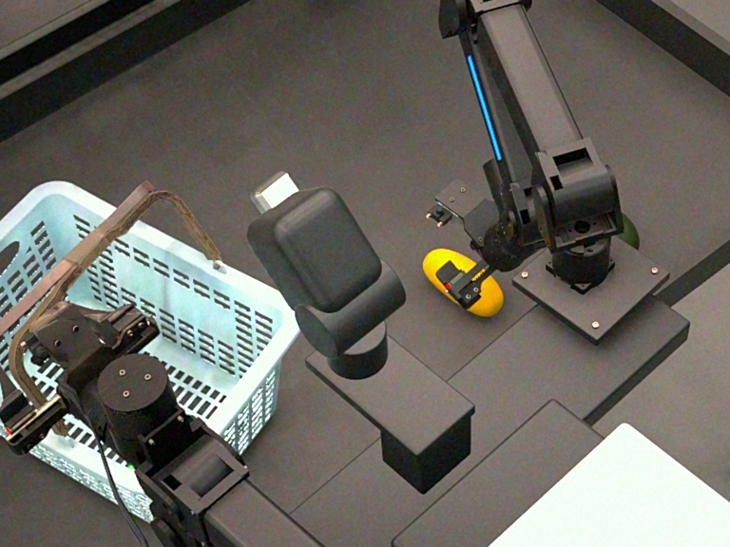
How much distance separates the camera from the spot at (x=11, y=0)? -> Close to 2.4 m.
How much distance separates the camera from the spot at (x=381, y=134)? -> Close to 2.3 m.
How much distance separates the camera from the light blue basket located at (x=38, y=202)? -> Close to 1.9 m.
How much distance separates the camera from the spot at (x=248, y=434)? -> Close to 1.9 m.
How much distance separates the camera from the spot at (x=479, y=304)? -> Close to 2.0 m.
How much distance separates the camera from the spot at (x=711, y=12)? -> Close to 3.5 m.
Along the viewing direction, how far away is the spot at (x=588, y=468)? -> About 1.4 m from the camera.
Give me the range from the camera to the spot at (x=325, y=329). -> Approximately 1.5 m.
